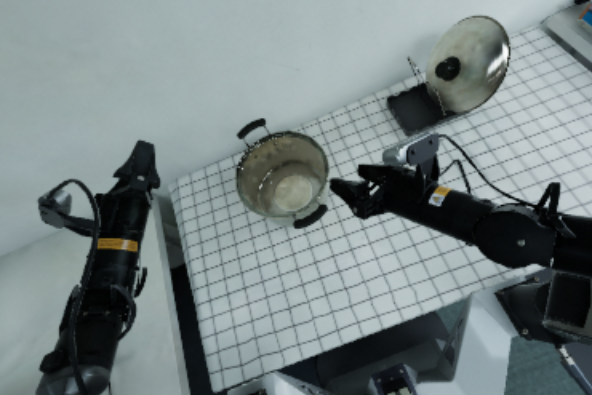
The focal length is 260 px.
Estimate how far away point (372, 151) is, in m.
0.725
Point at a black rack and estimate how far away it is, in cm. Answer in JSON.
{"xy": [413, 117], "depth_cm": 73.7}
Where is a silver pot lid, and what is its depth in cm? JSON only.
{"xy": [479, 48], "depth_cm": 57.1}
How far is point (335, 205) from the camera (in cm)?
68.7
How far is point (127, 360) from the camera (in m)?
0.638
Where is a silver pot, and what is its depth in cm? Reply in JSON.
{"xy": [309, 167], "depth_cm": 73.9}
